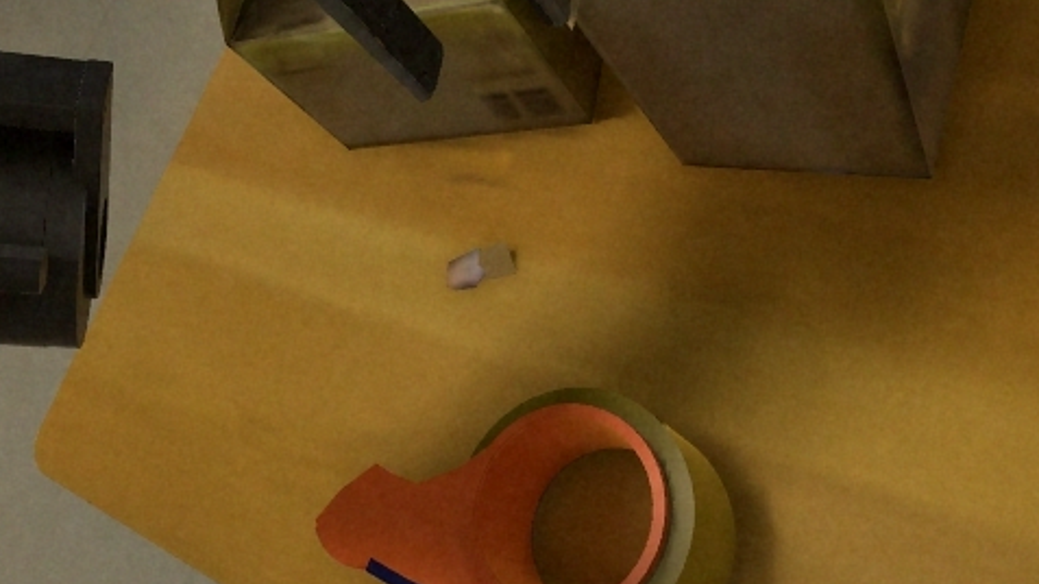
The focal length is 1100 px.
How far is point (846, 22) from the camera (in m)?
0.354
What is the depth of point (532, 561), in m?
0.449
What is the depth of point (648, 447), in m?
0.392
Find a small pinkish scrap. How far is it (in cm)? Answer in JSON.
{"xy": [493, 264], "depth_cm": 52.3}
